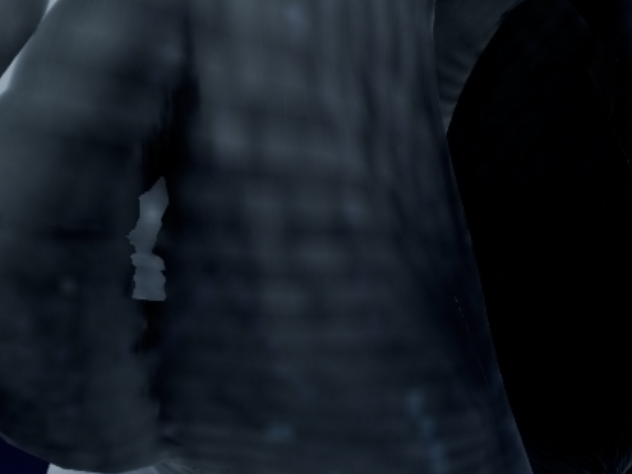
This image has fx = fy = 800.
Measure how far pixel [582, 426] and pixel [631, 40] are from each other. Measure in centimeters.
Roughly 6.0 centimeters in a straight line.
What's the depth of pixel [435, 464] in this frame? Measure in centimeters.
Depth: 5.5 centimeters.
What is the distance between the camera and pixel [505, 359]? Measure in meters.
The camera is 0.107 meters from pixel [505, 359].
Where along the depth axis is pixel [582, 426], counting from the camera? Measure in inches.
I'd estimate 4.2 inches.
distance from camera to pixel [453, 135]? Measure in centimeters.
10.7 centimeters or so.
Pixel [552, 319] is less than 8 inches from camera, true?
Yep.
